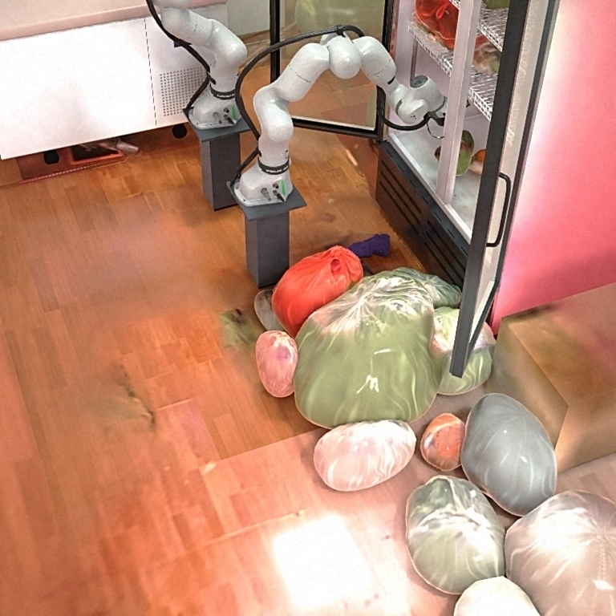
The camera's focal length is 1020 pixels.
Please report the distance between the lens and the glass fridge door at (x=527, y=53).
2.78m.
Please report the distance between the lens and the small pink bag at (x=272, y=347).
3.60m.
Please report the distance between the lens and the red plastic bag at (x=293, y=310).
3.69m.
Please report the distance between the lens and the large green bag at (x=378, y=322).
3.45m.
